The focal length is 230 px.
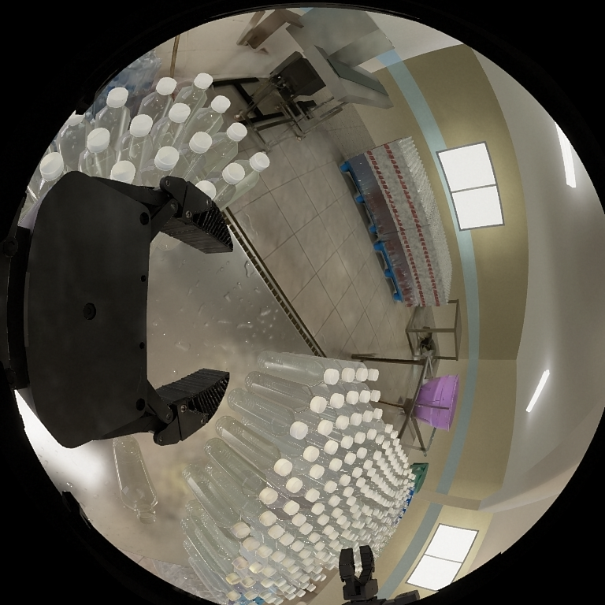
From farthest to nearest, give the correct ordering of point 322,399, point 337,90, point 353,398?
point 337,90, point 353,398, point 322,399

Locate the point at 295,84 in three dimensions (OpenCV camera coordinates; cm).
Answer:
(-5.0, -145.1, 105.8)

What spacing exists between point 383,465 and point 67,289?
873 mm

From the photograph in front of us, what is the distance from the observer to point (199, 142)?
0.767ft

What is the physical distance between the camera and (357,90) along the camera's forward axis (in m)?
1.08

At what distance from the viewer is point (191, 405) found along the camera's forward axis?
0.12 meters

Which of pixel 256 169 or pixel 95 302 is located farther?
pixel 256 169

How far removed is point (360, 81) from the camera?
113.5 cm

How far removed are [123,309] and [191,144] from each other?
0.942 ft

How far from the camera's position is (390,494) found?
2.262 feet

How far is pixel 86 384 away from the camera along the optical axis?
0.142ft

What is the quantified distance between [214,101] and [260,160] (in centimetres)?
13.2

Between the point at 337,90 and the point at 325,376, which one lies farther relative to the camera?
the point at 337,90

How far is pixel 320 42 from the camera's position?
2.668 feet

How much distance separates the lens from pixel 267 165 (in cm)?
31.7

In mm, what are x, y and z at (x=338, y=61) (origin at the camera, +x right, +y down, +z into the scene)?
(249, -1676, 963)

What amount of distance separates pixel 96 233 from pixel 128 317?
3.0cm
